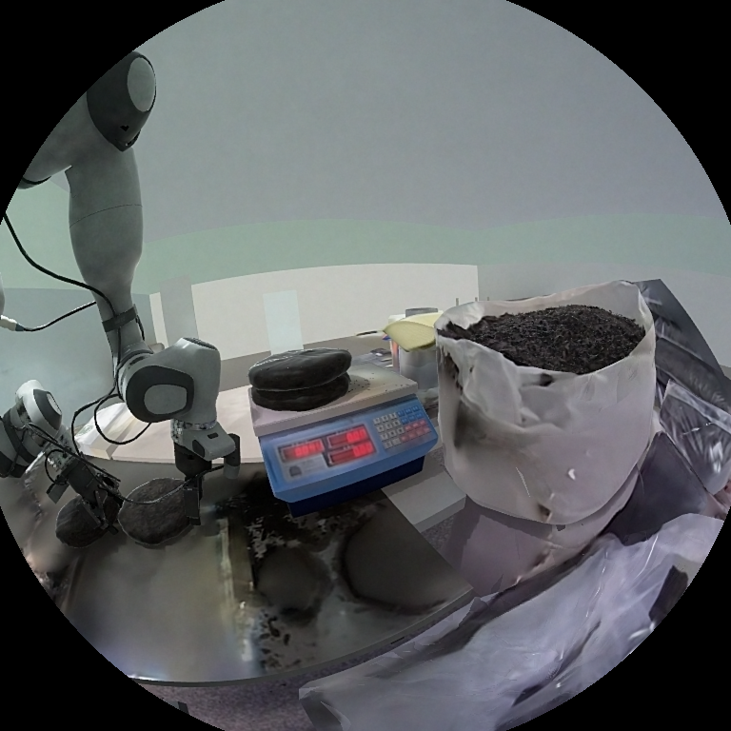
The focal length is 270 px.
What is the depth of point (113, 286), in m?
0.249
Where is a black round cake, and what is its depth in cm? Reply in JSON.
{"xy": [315, 366], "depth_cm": 46.2}
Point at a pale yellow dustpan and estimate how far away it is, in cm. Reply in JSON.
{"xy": [417, 330], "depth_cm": 86.8}
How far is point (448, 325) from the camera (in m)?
0.593
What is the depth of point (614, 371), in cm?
32.0
